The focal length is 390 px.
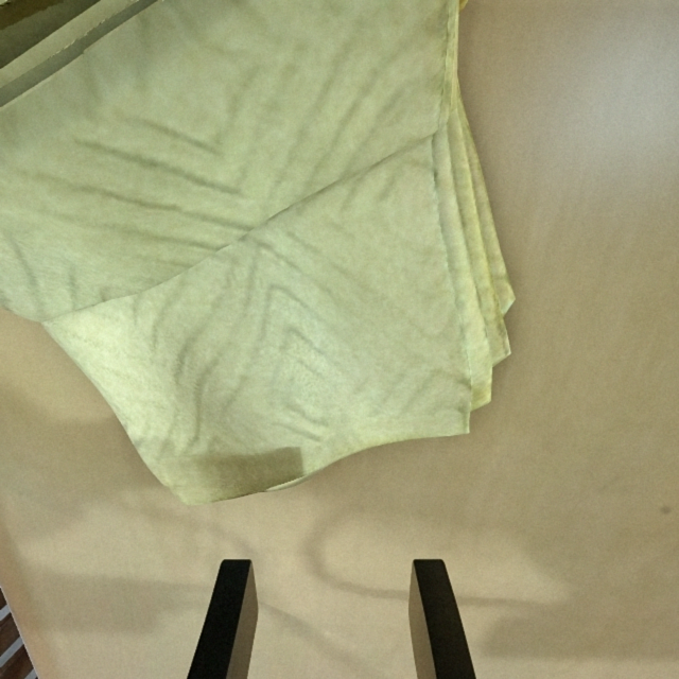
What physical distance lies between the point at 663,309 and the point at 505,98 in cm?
10.9

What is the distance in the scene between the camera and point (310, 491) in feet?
0.676

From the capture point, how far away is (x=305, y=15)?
81mm

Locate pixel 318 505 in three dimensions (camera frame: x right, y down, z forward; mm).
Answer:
(-11, 88, 210)

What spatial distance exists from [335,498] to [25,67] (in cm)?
19.9

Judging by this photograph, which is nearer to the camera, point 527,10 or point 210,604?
point 210,604

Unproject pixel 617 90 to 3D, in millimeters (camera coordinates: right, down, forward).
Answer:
(94, -84, 133)

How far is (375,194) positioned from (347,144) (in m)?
0.017

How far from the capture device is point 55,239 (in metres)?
0.101

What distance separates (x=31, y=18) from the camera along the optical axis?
0.093m

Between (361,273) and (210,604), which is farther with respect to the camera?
(361,273)

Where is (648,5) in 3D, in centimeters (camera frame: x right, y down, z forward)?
(9.7, -10.5, 12.4)

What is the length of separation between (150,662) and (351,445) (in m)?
0.250

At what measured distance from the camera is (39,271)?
0.112m

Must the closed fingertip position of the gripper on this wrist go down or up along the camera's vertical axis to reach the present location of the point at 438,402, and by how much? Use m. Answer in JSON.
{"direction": "up", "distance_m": 0.037}

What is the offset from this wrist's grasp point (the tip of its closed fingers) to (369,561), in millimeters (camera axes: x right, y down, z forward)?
(18, 67, 127)

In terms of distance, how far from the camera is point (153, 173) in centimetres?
9.5

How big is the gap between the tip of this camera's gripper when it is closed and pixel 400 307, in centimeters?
8.3

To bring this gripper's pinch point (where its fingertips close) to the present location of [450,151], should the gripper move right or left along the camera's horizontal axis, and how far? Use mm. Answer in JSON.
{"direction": "right", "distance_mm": 37}

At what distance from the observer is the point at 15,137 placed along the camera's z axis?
80mm

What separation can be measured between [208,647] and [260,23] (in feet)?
0.404

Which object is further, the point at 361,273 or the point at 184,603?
the point at 184,603

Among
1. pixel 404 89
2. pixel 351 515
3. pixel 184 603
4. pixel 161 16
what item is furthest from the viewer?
pixel 184 603

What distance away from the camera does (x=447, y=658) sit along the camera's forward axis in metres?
0.075

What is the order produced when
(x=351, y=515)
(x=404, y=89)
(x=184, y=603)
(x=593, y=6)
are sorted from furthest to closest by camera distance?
(x=184, y=603) → (x=351, y=515) → (x=593, y=6) → (x=404, y=89)

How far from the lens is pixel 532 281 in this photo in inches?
6.29

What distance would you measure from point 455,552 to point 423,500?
4.4cm
